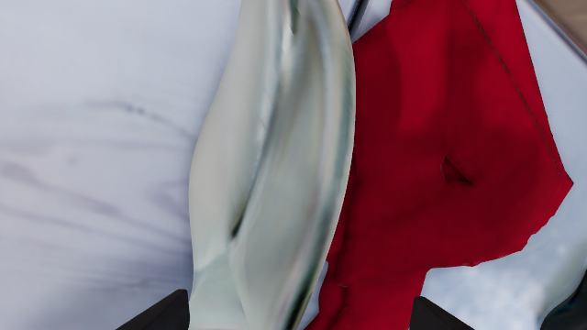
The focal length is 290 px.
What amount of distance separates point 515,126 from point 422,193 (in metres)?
0.12

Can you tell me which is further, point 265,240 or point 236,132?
point 236,132

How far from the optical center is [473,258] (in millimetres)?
316

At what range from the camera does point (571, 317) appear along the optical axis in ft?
1.39

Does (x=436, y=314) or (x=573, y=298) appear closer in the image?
(x=436, y=314)

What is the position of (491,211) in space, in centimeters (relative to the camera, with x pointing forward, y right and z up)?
(30.4, 20.7, -4.8)

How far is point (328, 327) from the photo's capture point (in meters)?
0.28

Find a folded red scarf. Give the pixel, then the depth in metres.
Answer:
(501, 27), 0.251 metres

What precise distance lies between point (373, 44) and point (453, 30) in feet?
0.24

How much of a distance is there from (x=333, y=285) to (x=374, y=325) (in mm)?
74

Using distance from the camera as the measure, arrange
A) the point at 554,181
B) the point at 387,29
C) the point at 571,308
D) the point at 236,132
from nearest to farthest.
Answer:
the point at 236,132, the point at 387,29, the point at 554,181, the point at 571,308

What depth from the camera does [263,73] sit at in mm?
119

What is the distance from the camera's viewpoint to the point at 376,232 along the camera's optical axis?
252mm

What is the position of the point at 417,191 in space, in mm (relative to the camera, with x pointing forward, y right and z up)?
(260, 111, -23)

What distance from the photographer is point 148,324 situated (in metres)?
0.07

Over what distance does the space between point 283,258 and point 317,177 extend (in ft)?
0.11

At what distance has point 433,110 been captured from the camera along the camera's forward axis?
23.8cm

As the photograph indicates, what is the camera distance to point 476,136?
267mm
